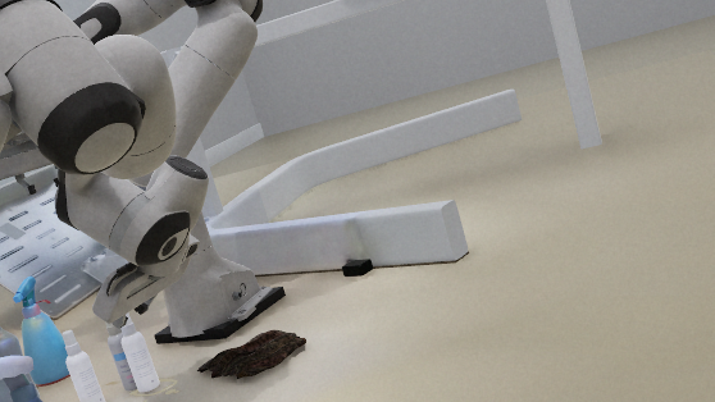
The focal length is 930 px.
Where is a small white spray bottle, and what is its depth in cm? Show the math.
Location: (145, 375)
Endpoints: (130, 335), (150, 390)
Apparent size = sqrt((150 - 130)^2 + (390 - 335)^2) = 59 px
True size: about 9.6 cm
Distance = focal length * true size / apparent size = 930 * 9.6 / 59 = 151.3 cm
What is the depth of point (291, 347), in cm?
145.9
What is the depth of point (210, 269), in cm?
168.8
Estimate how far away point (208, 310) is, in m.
1.680
